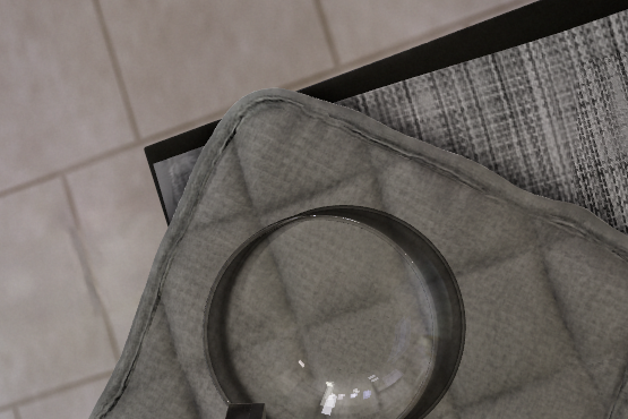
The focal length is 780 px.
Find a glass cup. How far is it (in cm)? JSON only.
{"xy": [287, 323], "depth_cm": 32.7}
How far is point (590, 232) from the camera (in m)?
0.317
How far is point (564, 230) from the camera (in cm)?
31.9
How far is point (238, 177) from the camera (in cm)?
34.3
